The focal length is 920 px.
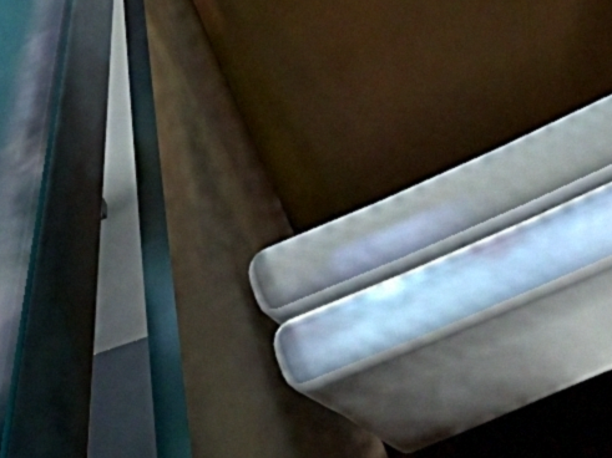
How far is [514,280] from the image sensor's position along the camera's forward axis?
234 mm

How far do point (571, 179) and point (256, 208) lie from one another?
0.14 meters

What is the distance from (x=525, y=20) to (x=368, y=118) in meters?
0.08

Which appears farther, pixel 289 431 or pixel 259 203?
pixel 259 203

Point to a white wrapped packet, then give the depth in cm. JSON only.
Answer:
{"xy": [535, 275], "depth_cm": 23.4}

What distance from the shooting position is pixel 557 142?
0.794 ft

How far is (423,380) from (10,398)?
178 mm

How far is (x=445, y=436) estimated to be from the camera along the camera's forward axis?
45.2 centimetres

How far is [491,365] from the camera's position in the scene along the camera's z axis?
1.004 feet

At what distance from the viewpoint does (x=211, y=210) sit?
24.7 cm

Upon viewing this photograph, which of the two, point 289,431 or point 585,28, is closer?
point 289,431

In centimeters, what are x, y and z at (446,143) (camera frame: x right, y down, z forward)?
(6.7, -4.0, 44.1)

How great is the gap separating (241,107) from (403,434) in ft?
0.53

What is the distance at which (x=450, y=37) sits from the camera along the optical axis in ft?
1.33

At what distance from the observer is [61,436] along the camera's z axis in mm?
142

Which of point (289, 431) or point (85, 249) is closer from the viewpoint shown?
point (85, 249)

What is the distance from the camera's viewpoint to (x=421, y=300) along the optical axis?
0.24 meters

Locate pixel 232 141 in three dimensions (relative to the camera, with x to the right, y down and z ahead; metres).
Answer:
(-0.027, -0.032, 0.343)
